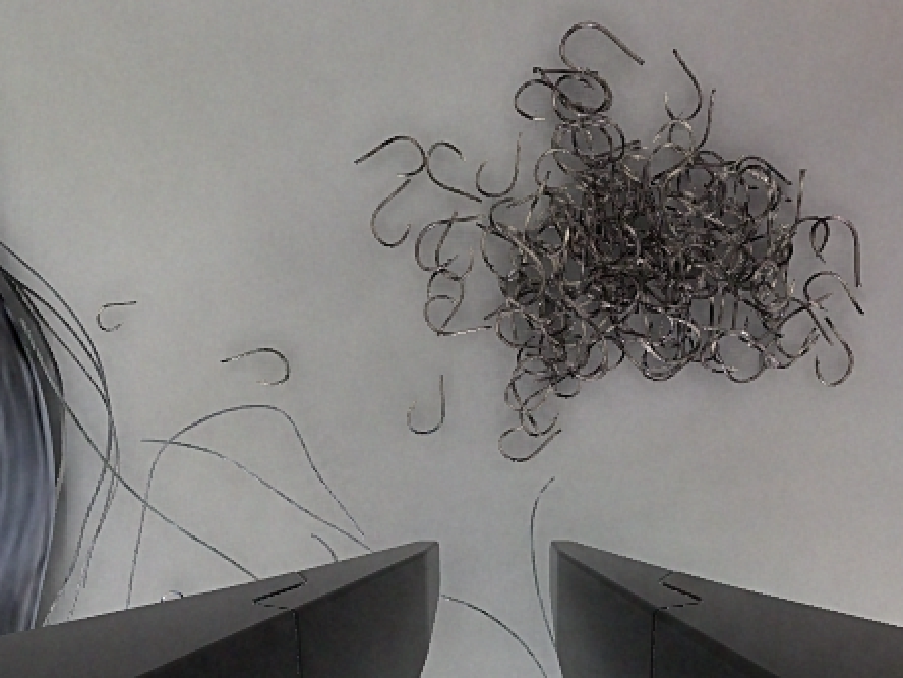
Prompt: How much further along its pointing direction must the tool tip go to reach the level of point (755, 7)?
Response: 1.4in in the pointing direction.

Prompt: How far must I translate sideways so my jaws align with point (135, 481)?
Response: 3.7in left.

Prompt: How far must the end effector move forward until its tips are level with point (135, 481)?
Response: Still 1.2in.

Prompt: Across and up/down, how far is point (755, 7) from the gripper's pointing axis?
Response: It's 2.4in right and 4.7in up.

